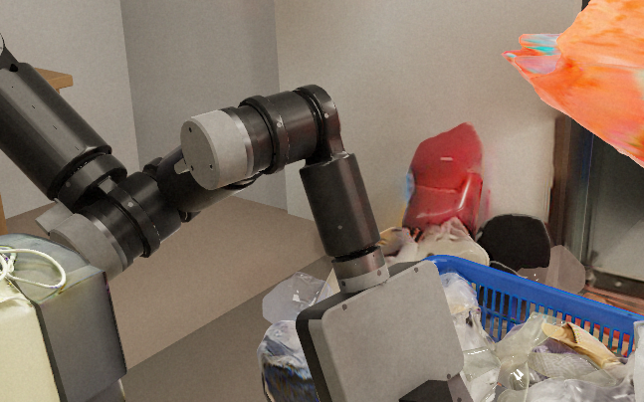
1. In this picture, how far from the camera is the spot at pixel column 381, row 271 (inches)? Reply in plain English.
28.8 in or so.
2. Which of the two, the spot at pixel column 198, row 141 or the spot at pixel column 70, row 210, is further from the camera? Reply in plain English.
The spot at pixel column 70, row 210 sits farther back.
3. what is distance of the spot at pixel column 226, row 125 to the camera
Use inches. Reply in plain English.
I'd estimate 26.2 in.
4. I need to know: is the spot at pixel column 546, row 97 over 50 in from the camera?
no
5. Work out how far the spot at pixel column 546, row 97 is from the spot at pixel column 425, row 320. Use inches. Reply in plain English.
Straight line: 9.5 in.
